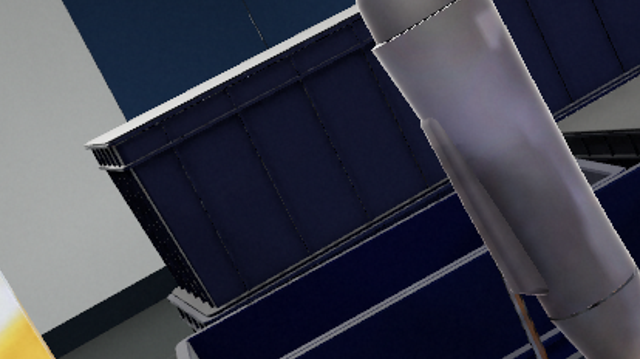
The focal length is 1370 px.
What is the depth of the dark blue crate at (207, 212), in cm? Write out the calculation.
Real size ~ 32.9 cm
Edges: (224, 83), (320, 255)
Apparent size = sqrt((320 - 224)**2 + (255 - 83)**2) = 197 px
Depth = focal length * real size / apparent size = 1370 * 32.9 / 197 = 228.8 cm
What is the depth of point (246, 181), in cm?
225.4
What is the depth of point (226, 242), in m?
2.246
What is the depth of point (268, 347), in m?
2.174
